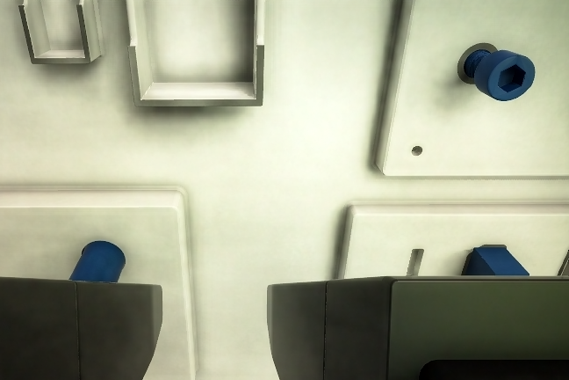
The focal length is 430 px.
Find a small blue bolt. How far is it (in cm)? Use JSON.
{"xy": [493, 80], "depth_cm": 11.7}
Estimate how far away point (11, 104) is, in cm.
15.0
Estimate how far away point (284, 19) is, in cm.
13.6
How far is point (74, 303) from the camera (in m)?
0.07
